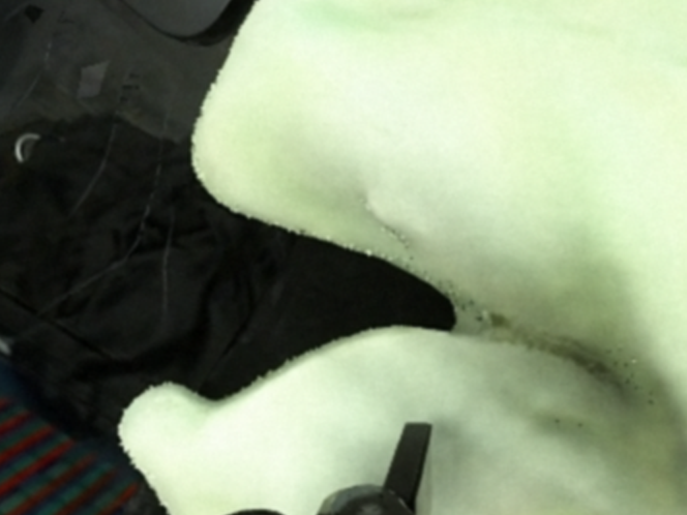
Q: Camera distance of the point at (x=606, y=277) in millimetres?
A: 130 millimetres
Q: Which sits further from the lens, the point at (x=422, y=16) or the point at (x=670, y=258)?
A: the point at (x=422, y=16)
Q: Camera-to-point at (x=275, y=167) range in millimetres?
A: 167 millimetres
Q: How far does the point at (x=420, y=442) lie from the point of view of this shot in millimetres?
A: 141 millimetres
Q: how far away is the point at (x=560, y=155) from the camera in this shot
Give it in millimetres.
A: 136 millimetres
